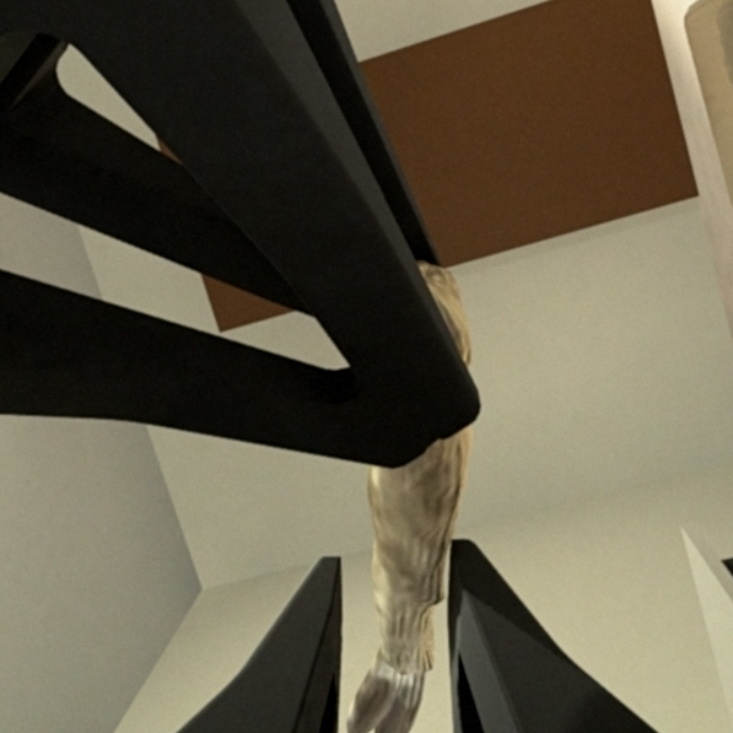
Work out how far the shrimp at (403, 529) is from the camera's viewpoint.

~10.5 centimetres

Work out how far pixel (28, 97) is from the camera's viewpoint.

~10.2 centimetres

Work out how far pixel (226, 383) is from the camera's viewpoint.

~8.1 centimetres

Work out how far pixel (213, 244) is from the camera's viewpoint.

~10.7 centimetres

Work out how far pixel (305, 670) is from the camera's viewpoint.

~7.8 centimetres

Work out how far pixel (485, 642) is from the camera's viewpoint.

~7.8 centimetres

